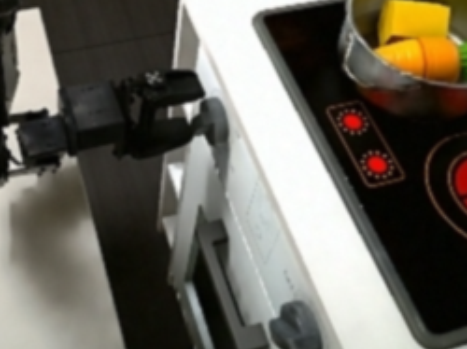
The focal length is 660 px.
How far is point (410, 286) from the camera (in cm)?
39.3
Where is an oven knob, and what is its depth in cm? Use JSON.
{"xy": [294, 325], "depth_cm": 43.4}
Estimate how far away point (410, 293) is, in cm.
39.0
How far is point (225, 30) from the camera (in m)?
0.52
